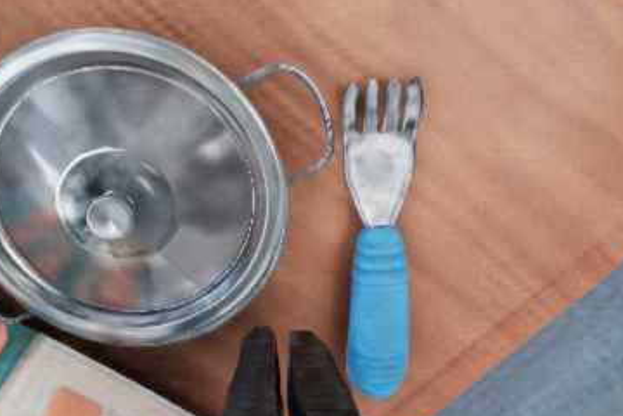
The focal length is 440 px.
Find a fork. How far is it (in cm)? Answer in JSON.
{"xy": [367, 165], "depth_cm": 15.7}
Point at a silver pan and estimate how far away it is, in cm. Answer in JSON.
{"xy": [310, 85], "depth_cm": 12.5}
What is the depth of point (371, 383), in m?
0.175
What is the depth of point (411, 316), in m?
0.183
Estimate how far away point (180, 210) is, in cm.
13.0
